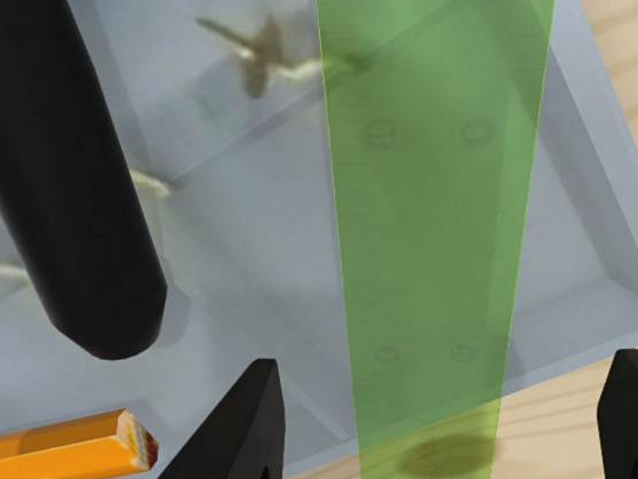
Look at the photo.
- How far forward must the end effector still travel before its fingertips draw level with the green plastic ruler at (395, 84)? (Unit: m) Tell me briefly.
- Around 0.035 m forward.
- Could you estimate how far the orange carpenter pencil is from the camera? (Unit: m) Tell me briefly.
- 0.152 m or so.
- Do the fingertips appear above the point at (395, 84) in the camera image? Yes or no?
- No.
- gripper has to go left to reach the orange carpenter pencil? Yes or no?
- yes
